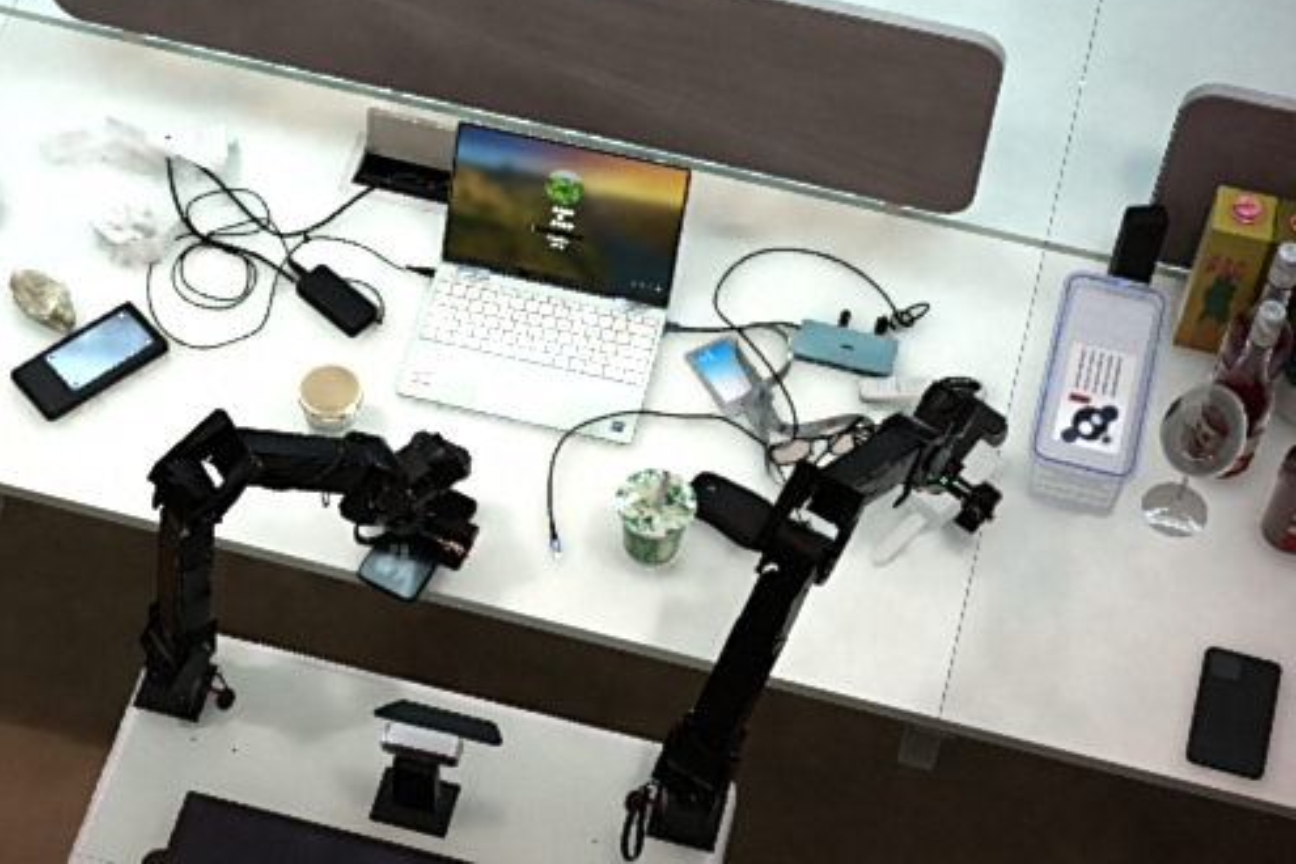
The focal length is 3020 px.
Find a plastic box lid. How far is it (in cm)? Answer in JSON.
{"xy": [1106, 312], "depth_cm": 369.3}
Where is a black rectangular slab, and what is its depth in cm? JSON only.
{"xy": [1226, 695], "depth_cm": 349.3}
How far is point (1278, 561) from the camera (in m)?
3.612
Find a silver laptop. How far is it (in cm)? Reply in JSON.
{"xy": [538, 218], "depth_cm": 379.1}
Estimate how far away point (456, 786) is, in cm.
342.5
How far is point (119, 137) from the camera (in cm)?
394.3
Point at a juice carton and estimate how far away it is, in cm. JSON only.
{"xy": [1221, 247], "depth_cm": 362.7}
